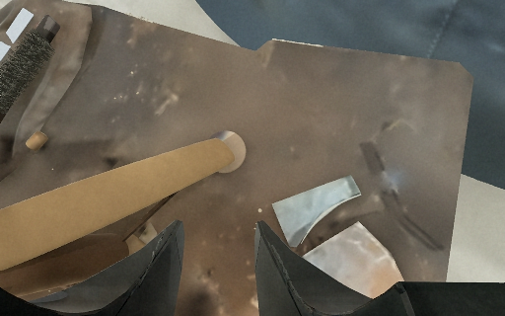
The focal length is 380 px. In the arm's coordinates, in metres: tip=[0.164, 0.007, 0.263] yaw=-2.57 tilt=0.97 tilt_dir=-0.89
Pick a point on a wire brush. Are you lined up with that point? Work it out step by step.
Wire brush: pixel (10, 84)
Going straight down, the gripper lands at: (262, 222)
Gap right in the picture ≈ -0.236 m
Gap up in the picture ≈ 0.123 m
Picture right, in the arm's axes = (cos(yaw), sin(yaw)) = (cos(-2.57), sin(-2.57)) = (-0.841, -0.541)
Picture up, in the arm's axes = (-sin(yaw), cos(yaw)) = (0.541, -0.841)
Move = gap right · picture right + gap up · picture up = -0.236 · (-0.841, -0.541) + 0.123 · (0.541, -0.841) = (0.265, 0.024) m
Goal = tip + move = (0.164, 0.007) + (0.265, 0.024) = (0.429, 0.031) m
Length of the move = √(0.265² + 0.024²) = 0.266 m
Lined up (within 0.02 m)? 0.266 ≥ 0.02, so no
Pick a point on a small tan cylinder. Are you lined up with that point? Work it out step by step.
Small tan cylinder: pixel (35, 138)
Going straight down, the gripper lands at: (262, 222)
Gap right in the picture ≈ -0.229 m
Gap up in the picture ≈ 0.078 m
Picture right, in the arm's axes = (cos(yaw), sin(yaw)) = (cos(-2.57), sin(-2.57)) = (-0.841, -0.541)
Picture up, in the arm's axes = (-sin(yaw), cos(yaw)) = (0.541, -0.841)
Move = gap right · picture right + gap up · picture up = -0.229 · (-0.841, -0.541) + 0.078 · (0.541, -0.841) = (0.235, 0.058) m
Goal = tip + move = (0.164, 0.007) + (0.235, 0.058) = (0.399, 0.065) m
Length of the move = √(0.235² + 0.058²) = 0.242 m
Lined up (within 0.02 m)? 0.242 ≥ 0.02, so no
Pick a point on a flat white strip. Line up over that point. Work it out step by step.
Flat white strip: pixel (13, 36)
Going straight down, the gripper lands at: (262, 222)
Gap right in the picture ≈ -0.263 m
Gap up in the picture ≈ 0.187 m
Picture right, in the arm's axes = (cos(yaw), sin(yaw)) = (cos(-2.57), sin(-2.57)) = (-0.841, -0.541)
Picture up, in the arm's axes = (-sin(yaw), cos(yaw)) = (0.541, -0.841)
Move = gap right · picture right + gap up · picture up = -0.263 · (-0.841, -0.541) + 0.187 · (0.541, -0.841) = (0.322, -0.015) m
Goal = tip + move = (0.164, 0.007) + (0.322, -0.015) = (0.486, -0.008) m
Length of the move = √(0.322² + (-0.015)²) = 0.322 m
Lined up already (within 0.02 m)? 0.322 ≥ 0.02, so no
